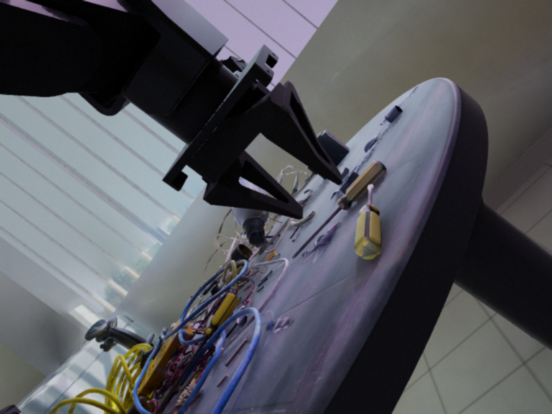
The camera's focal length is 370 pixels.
the blue cord at (180, 328) observed depth (inches):
23.2
the yellow extension cord coil at (110, 403) observed depth (inches):
30.1
the flat screwdriver at (370, 213) observed depth (inches):
11.5
